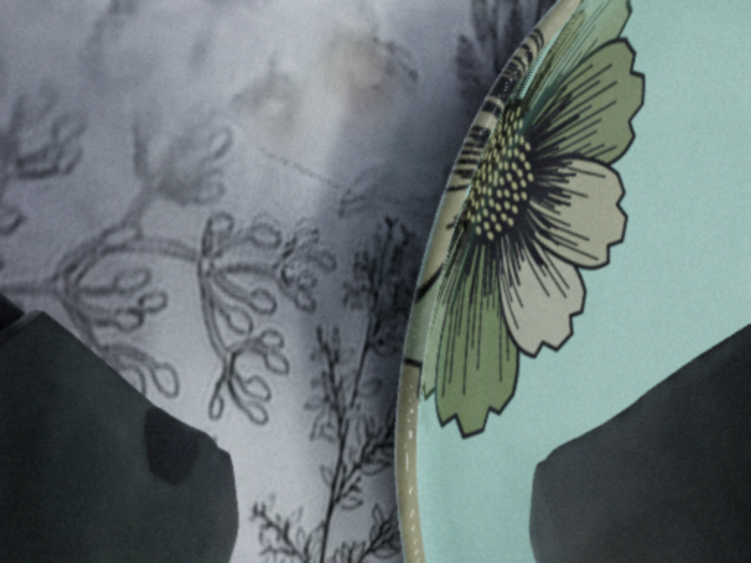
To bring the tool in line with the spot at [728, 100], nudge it right.
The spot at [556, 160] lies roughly 8 cm from the fingertips.
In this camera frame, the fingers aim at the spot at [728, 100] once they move up.
